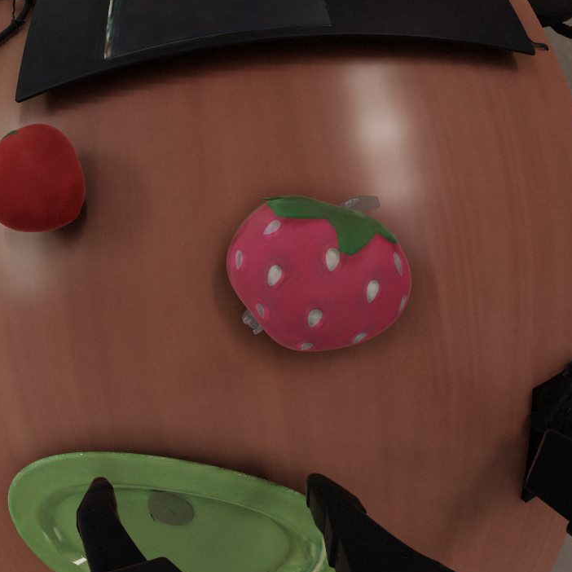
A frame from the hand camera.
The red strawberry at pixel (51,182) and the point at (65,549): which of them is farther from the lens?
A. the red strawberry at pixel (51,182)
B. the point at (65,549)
B.
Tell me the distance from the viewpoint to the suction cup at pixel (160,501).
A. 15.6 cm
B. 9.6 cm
A.
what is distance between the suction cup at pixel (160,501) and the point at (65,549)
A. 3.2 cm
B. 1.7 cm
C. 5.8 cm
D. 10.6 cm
D.
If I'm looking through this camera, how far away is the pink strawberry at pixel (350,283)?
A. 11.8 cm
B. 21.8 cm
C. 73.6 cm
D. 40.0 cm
A.
